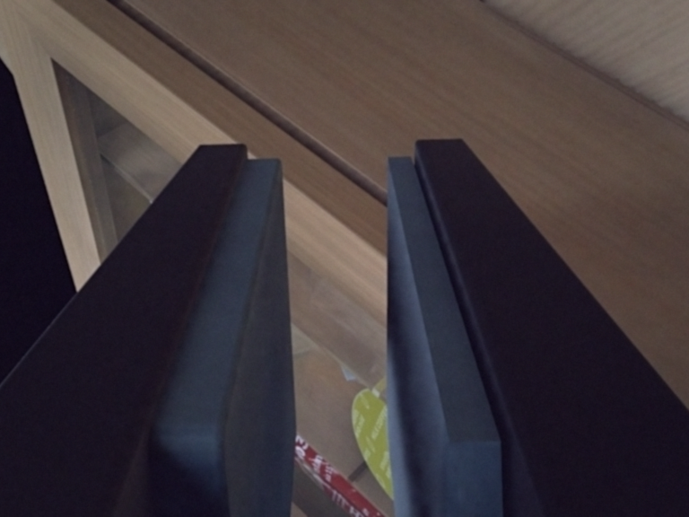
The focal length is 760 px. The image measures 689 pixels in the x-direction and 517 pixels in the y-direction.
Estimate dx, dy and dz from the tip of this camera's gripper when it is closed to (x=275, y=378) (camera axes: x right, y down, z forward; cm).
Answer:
(-0.4, 0.4, -1.6)

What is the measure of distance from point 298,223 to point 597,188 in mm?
70

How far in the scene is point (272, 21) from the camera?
0.20m

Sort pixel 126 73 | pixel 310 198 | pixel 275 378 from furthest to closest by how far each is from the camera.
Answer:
pixel 126 73 > pixel 310 198 > pixel 275 378

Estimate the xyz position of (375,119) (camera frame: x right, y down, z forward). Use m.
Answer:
(0.007, -0.033, 0.183)

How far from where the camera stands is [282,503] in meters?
0.06

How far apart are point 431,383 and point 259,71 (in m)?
0.16

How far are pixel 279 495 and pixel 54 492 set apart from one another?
3.1 cm

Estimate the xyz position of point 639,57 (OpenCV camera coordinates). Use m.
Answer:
(0.075, -0.051, 0.195)

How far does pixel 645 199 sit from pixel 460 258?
148mm

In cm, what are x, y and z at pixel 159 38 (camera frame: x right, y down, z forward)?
(-4.8, -5.8, 19.9)

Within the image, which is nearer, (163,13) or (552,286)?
(552,286)

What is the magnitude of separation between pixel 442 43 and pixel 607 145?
5.2 centimetres

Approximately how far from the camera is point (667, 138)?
0.624ft

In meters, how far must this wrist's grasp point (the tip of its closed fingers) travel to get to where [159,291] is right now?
0.03

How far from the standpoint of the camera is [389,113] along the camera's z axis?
18.5 centimetres

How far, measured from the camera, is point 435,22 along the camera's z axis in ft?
0.69

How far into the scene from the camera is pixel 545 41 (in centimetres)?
21.0

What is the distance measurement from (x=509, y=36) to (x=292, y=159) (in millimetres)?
79

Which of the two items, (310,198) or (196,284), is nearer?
(196,284)

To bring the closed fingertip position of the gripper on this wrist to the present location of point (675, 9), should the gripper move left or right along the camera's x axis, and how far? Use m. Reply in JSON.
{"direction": "right", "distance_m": 0.080}

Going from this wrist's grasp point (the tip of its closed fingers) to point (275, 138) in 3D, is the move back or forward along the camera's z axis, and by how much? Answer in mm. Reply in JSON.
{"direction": "forward", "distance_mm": 104}

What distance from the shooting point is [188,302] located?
1.54 inches

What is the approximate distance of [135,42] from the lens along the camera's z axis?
190mm

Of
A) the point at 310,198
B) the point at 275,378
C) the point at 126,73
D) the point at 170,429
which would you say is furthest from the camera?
the point at 126,73

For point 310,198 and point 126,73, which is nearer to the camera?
point 310,198

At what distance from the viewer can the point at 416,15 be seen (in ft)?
0.69
